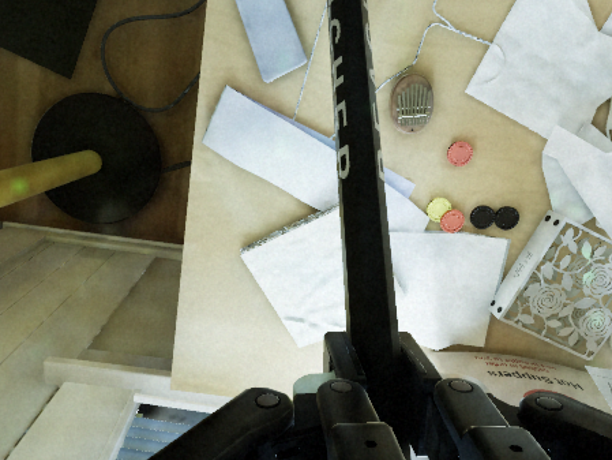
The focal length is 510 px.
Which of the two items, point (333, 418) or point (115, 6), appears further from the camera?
point (115, 6)

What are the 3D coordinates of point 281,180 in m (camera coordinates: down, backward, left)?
(-0.062, -0.641, 0.032)

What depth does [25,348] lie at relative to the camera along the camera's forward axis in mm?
845

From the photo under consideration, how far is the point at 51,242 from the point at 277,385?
92.4 centimetres

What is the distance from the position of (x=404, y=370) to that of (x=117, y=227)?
139.9 cm

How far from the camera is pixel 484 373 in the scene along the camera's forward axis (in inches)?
27.00

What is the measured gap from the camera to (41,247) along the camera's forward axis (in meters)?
1.311

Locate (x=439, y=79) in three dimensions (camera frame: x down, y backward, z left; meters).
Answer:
(-0.185, -0.642, -0.164)

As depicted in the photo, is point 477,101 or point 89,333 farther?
point 89,333

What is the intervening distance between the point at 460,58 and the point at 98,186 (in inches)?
40.71

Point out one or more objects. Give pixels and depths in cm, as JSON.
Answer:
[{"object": "long white paper strip", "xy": [256, 133], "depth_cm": 62.5}, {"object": "barrier post", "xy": [86, 145], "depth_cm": 131.1}, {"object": "grey eraser", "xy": [263, 26], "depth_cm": 60.0}]

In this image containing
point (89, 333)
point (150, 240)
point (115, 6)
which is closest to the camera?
point (89, 333)

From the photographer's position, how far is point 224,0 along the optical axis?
0.605 meters

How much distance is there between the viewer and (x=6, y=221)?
1397 millimetres

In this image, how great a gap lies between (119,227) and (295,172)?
94.5cm

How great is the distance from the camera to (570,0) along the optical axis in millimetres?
615

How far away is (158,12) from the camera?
1.291 meters

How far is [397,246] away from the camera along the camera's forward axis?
0.683 metres
